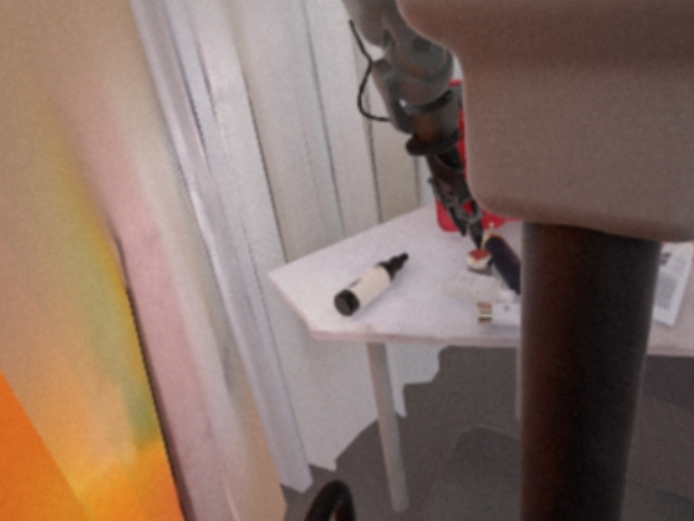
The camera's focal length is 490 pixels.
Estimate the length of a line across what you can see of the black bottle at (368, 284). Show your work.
Real span ≈ 11.7 cm
Edges: (338, 309), (393, 265)
Span in the image = √((393 - 338)² + (309 - 265)²) = 70 px
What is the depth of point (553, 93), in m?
0.363
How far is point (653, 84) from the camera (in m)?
0.330
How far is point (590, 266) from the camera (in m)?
0.423
